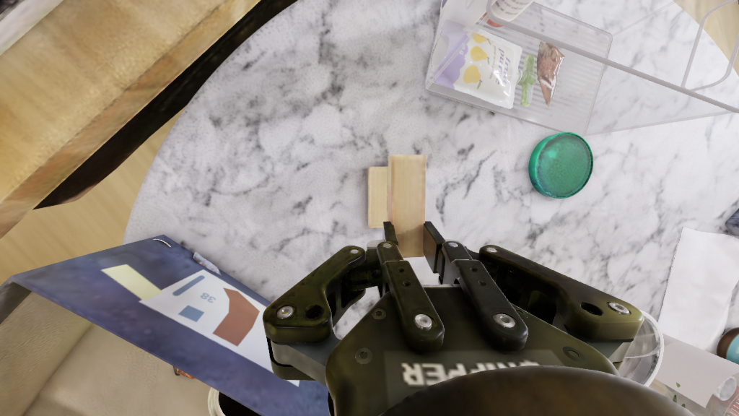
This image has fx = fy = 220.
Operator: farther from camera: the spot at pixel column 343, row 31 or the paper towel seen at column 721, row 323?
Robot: The paper towel seen at column 721, row 323.
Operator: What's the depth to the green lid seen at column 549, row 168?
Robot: 11.8 inches.
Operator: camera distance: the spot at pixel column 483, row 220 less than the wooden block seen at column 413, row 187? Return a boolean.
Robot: False
